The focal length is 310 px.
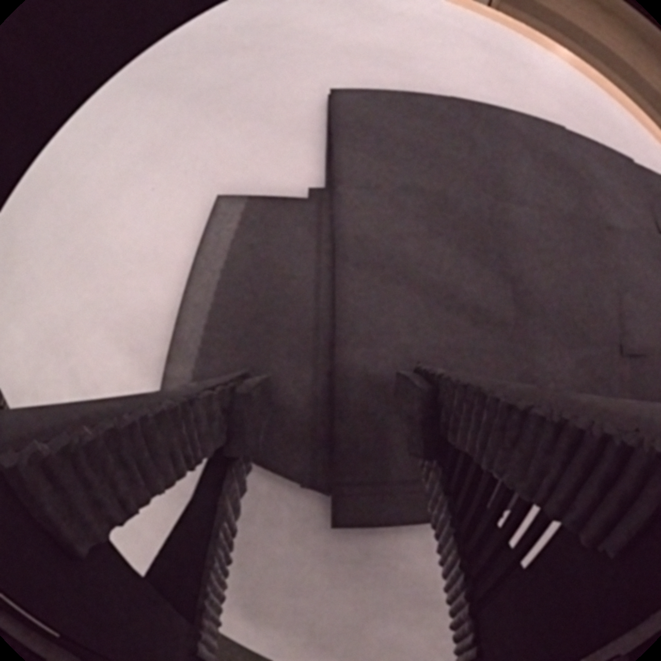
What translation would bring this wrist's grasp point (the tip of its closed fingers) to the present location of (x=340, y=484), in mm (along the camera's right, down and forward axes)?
(3, 36, 17)

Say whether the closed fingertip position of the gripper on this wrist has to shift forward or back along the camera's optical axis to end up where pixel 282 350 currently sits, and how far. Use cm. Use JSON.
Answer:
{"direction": "forward", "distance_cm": 2.9}

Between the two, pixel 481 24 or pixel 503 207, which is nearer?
pixel 503 207

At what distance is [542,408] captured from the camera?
0.029 metres

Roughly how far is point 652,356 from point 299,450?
180 millimetres

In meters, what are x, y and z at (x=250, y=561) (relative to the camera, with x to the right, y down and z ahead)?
(-0.034, 0.097, 0.102)

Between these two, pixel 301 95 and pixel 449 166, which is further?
pixel 301 95

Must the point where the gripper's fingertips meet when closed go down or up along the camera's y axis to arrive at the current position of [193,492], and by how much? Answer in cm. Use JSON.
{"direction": "down", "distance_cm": 1.9}

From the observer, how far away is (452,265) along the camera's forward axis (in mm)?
111

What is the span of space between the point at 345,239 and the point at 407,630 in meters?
0.178

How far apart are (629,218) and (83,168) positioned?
34.6 cm

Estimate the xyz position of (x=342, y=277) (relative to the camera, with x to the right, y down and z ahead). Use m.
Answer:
(0.004, -0.019, 0.111)

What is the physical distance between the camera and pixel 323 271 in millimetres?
116

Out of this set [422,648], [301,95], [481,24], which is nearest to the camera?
[422,648]

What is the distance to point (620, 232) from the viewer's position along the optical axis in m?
0.113

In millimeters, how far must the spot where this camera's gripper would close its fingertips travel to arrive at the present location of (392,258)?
58

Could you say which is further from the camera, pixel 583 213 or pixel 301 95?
pixel 301 95

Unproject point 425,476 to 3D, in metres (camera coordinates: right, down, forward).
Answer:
(0.023, 0.035, 0.066)

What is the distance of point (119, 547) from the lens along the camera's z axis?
0.335ft

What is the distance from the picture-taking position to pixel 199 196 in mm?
130

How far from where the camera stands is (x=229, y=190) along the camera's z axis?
13.0cm

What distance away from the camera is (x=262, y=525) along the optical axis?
105 mm

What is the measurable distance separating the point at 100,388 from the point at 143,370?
0.028 metres

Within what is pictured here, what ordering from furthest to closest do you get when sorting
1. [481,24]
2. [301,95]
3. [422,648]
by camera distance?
1. [481,24]
2. [301,95]
3. [422,648]

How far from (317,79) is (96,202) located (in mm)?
149

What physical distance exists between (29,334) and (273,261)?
0.520 ft

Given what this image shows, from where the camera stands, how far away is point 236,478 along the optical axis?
63 mm
